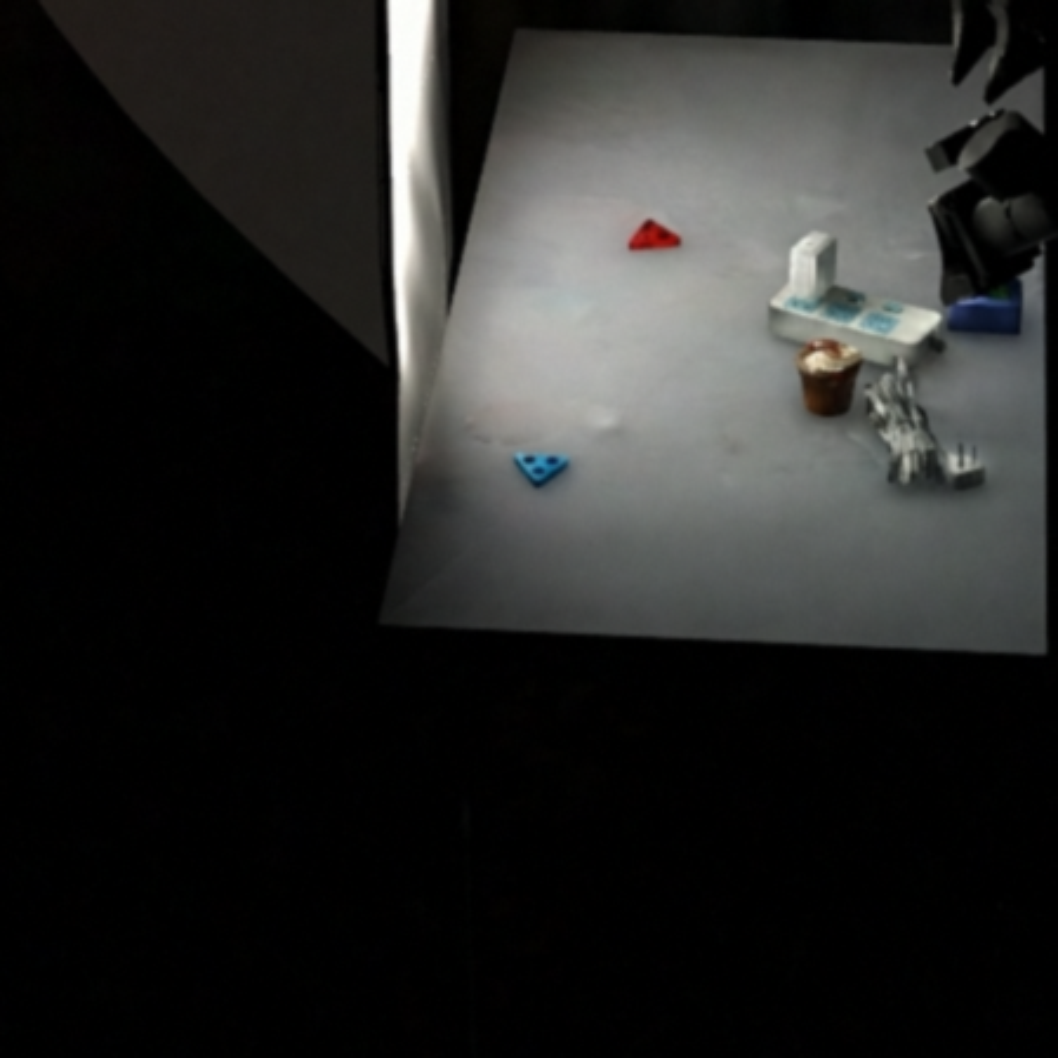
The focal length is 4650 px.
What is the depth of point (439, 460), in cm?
445.8
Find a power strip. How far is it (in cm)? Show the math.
Location: (875, 335)
Opposite edges: (770, 300), (946, 348)
Span in the image = √((946 - 770)² + (348 - 300)²) = 182 px
Real span ≈ 18.7 cm
Depth = focal length × real span / span in the image = 4650 × 18.7 / 182 = 477.8 cm
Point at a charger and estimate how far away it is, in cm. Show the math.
Location: (814, 267)
Opposite edges: (812, 230), (812, 301)
Span in the image = 301 - 230 = 71 px
Real span ≈ 7.2 cm
Depth = focal length × real span / span in the image = 4650 × 7.2 / 71 = 471.5 cm
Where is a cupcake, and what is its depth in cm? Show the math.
Location: (828, 371)
Opposite edges: (815, 414), (833, 339)
Span in the image = √((833 - 815)² + (414 - 339)²) = 77 px
Real span ≈ 7.6 cm
Depth = focal length × real span / span in the image = 4650 × 7.6 / 77 = 459.0 cm
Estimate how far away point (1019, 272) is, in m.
4.39
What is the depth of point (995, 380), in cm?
460.9
